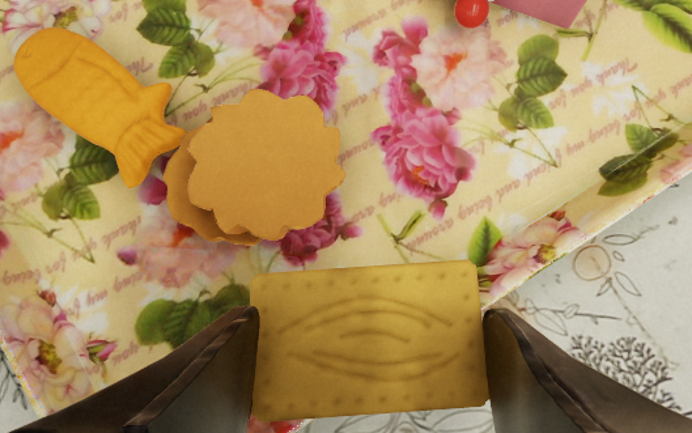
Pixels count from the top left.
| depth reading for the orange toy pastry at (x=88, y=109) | 202 millimeters |
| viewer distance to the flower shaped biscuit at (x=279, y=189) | 183 millimeters |
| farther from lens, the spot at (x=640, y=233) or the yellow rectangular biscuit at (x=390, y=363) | the spot at (x=640, y=233) |
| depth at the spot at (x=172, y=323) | 203 millimeters |
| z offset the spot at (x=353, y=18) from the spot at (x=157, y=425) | 137 millimeters |
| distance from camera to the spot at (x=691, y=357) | 200 millimeters |
